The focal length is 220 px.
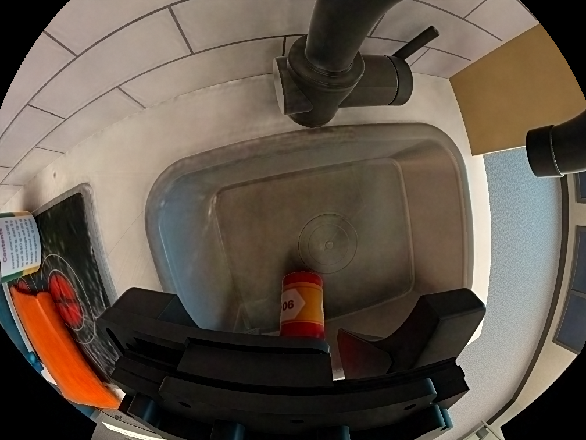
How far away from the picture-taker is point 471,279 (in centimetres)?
13.9

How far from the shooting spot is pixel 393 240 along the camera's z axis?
0.654ft

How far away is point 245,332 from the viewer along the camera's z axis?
0.12 m

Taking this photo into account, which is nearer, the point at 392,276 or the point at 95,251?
the point at 95,251

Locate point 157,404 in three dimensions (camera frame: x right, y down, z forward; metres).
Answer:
(-0.029, 0.040, 0.028)

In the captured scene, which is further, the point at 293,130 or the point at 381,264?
the point at 381,264

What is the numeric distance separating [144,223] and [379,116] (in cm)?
16.8

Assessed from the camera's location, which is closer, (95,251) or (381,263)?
(95,251)

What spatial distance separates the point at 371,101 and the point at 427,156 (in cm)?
9.2

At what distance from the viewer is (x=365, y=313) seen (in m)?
0.19

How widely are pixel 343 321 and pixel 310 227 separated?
0.317 ft

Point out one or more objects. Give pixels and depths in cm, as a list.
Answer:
- tap lever (417, 41): 7.1 cm

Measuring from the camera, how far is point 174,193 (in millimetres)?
123

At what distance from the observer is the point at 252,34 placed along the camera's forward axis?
0.08 m

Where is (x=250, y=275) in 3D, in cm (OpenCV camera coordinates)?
(-3.8, 4.9, 18.9)

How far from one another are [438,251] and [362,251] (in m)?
0.07

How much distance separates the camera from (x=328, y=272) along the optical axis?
195 mm

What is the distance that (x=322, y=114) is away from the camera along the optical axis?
0.343 ft
